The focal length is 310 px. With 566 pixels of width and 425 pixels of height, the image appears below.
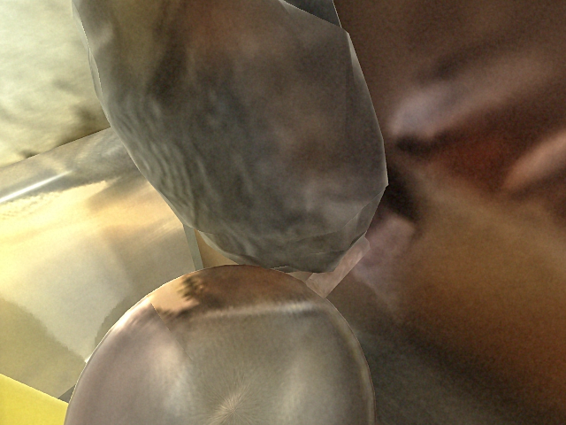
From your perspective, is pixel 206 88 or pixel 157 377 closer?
pixel 206 88

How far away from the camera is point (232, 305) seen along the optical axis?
0.134 meters

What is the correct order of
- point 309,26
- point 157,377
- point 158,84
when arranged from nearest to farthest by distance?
point 309,26 < point 158,84 < point 157,377

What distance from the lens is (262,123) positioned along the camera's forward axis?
0.247 ft

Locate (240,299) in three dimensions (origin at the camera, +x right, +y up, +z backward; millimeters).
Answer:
(-18, -37, -134)

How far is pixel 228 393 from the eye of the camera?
0.121 metres

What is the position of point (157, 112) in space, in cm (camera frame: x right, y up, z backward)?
(-3.7, 3.0, -9.4)

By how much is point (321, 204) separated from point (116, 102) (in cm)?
8.1

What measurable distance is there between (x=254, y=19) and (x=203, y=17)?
0.049 ft

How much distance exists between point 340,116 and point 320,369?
0.094m

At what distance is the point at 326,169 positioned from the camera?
0.247 feet

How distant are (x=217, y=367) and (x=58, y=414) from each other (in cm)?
6.0

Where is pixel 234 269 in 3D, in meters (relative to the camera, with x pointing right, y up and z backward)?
(-0.020, -0.023, -0.129)

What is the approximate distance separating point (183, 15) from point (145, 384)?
0.392ft

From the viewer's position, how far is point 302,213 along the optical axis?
0.085 m

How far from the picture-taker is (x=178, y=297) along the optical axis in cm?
12.6

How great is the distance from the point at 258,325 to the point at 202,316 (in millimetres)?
24

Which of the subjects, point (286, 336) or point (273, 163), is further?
point (286, 336)

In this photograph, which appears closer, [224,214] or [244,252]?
[224,214]

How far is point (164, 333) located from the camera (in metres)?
0.124

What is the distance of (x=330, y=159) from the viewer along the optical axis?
0.074 metres

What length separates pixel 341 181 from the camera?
78 mm

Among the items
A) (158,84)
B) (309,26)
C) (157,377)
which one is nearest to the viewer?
(309,26)
